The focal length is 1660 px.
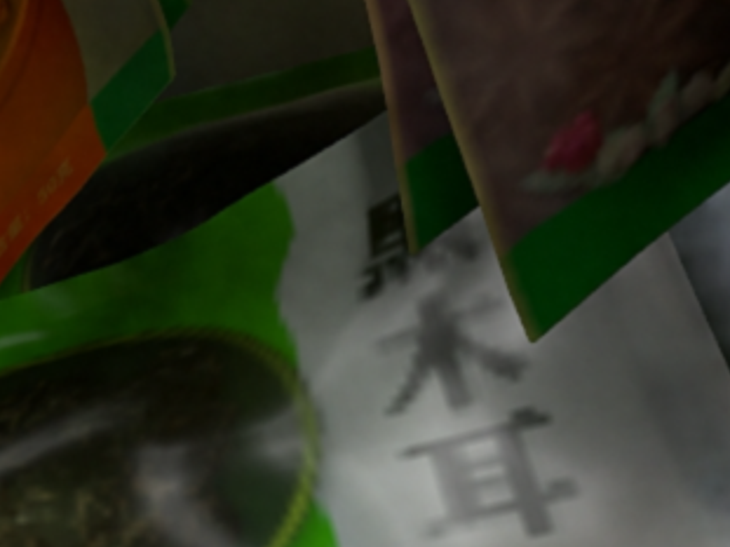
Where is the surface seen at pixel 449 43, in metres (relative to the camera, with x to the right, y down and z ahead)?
(0.009, -0.025, 0.181)

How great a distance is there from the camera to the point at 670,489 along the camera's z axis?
31.2 centimetres

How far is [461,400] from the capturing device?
0.323m

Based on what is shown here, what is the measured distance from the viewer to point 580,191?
0.201 meters

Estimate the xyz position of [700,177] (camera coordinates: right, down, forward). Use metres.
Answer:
(0.043, -0.012, 0.214)

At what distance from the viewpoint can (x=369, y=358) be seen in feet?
1.089

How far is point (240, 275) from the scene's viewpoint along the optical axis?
14.76 inches

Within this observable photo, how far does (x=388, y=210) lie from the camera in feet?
1.131

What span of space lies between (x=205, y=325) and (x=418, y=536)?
0.079 metres

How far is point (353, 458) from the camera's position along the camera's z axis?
1.072 ft

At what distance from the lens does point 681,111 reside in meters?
0.204

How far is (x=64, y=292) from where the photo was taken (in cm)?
40.5

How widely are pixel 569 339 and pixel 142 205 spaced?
0.206 metres

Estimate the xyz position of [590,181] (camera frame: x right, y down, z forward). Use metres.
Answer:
(0.027, -0.011, 0.201)

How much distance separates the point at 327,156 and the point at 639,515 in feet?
0.339
